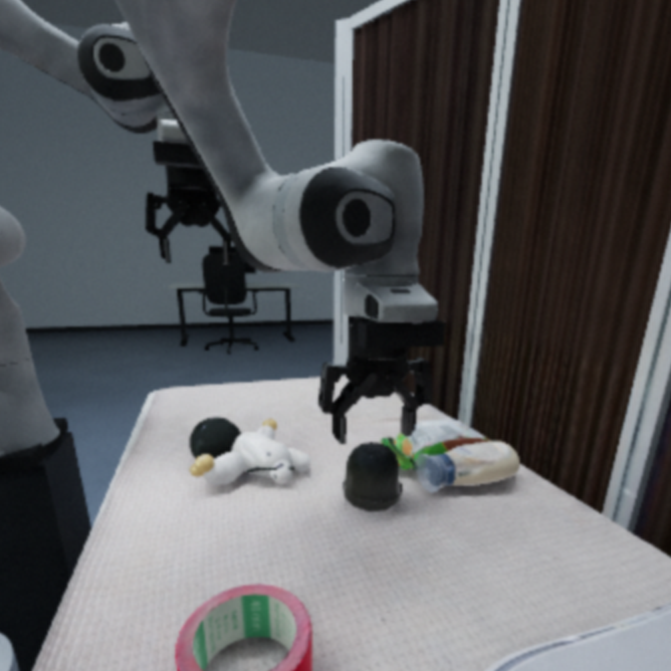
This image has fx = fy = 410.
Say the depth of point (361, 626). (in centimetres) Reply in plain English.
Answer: Roughly 33.6 cm from the viewpoint.
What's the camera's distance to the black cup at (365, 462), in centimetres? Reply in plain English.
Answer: The depth is 51.1 cm.
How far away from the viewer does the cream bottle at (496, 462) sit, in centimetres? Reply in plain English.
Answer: Estimated at 56.6 cm.
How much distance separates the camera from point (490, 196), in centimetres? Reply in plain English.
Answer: Estimated at 113.4 cm.
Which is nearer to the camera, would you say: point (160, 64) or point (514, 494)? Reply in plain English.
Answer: Point (160, 64) is the nearer one.
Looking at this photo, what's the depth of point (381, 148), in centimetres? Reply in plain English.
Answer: About 44.2 cm from the camera.
